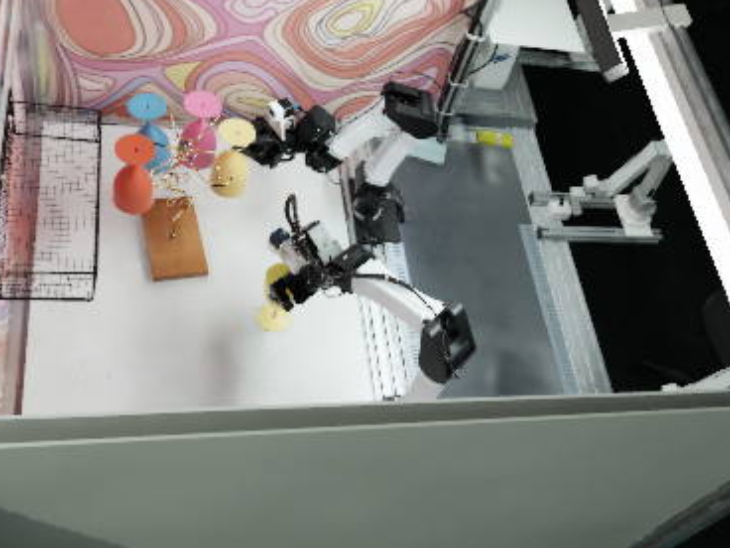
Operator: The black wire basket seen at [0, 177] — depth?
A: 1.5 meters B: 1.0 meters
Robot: A
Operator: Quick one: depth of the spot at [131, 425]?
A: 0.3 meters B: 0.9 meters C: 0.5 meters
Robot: B
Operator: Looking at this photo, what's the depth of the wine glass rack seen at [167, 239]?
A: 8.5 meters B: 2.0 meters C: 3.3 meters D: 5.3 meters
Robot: B
